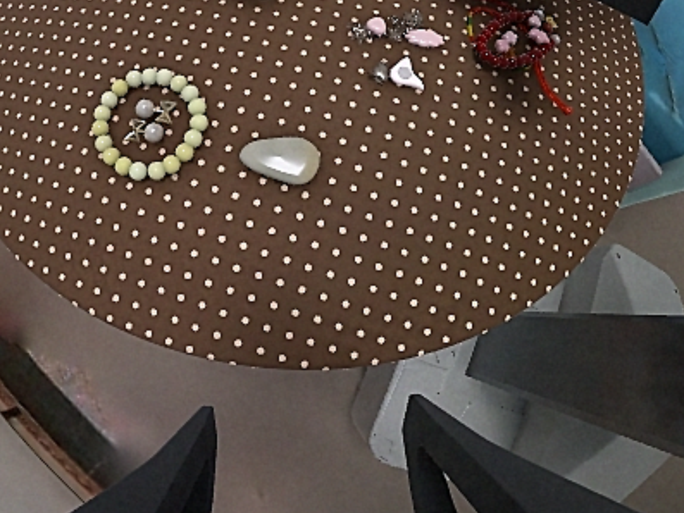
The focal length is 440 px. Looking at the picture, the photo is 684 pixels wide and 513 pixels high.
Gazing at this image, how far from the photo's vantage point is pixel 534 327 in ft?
1.86

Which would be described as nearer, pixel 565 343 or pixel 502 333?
pixel 565 343

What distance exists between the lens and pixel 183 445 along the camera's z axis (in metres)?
0.08

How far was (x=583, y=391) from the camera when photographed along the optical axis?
418mm

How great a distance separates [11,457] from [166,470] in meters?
0.94

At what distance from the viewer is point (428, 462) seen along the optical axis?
10.3 cm

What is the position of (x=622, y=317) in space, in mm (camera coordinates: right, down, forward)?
(308, 61, 405)

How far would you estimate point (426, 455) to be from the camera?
10.4 cm

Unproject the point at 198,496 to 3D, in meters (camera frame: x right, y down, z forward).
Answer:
(-0.034, 0.059, 0.091)

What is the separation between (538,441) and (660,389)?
39.6cm

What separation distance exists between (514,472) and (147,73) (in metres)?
0.25

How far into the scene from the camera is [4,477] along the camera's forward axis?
585mm

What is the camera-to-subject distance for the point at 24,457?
0.68m

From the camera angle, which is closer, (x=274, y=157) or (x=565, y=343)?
(x=274, y=157)

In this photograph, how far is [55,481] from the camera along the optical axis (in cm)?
70.8

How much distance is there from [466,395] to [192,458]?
714 millimetres

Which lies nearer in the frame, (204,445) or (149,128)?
(204,445)

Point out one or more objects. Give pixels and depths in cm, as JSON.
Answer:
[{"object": "charm bracelet", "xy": [424, 38], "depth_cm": 25.2}, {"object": "pale green pendant", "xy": [295, 154], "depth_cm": 22.8}, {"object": "red bead bracelet", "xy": [493, 59], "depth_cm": 25.1}, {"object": "light green bead bracelet", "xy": [109, 155], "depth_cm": 21.2}]
